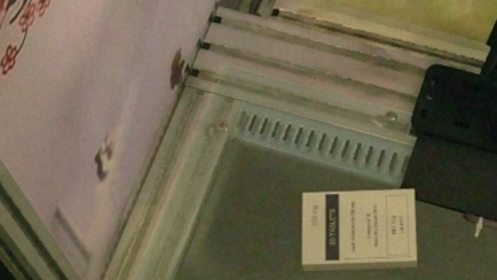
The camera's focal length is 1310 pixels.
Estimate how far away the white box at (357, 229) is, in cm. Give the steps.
Actual size ≈ 9.7 cm
Edges: (302, 231), (415, 228)
Apparent size = √((415 - 302)² + (231 - 228)²) = 113 px
Depth = focal length · actual size / apparent size = 1310 · 9.7 / 113 = 112.5 cm
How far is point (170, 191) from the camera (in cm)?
116.9
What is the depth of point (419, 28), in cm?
125.2
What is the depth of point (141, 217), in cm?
115.8
